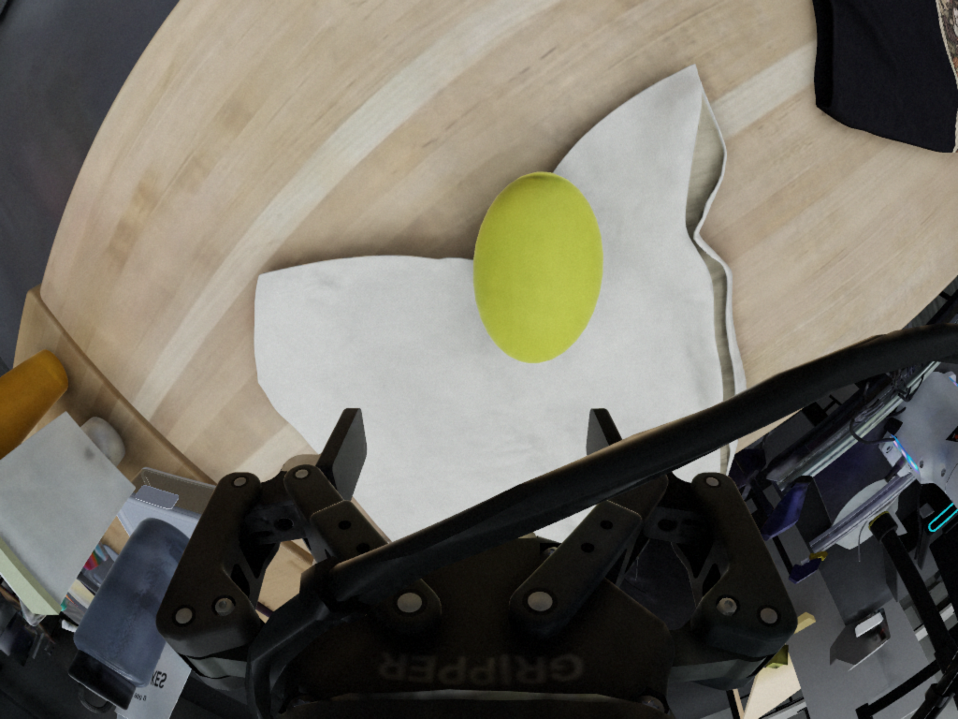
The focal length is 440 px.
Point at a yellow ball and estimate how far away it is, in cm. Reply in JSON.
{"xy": [545, 300], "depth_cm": 20.7}
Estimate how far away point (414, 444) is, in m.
0.352
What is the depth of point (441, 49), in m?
0.215
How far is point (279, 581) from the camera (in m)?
0.504
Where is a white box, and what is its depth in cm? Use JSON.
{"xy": [40, 480], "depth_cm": 24.0}
